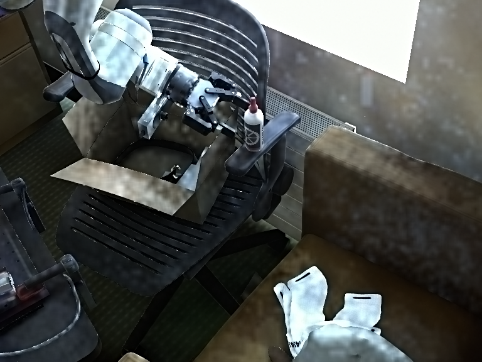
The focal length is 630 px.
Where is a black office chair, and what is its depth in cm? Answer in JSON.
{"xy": [254, 176], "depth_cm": 164.5}
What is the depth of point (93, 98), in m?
1.162
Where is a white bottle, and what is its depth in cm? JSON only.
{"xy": [250, 136], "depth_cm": 129.5}
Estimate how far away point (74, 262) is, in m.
1.107
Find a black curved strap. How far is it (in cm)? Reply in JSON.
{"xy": [157, 142], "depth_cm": 172.1}
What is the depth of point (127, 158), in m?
1.716
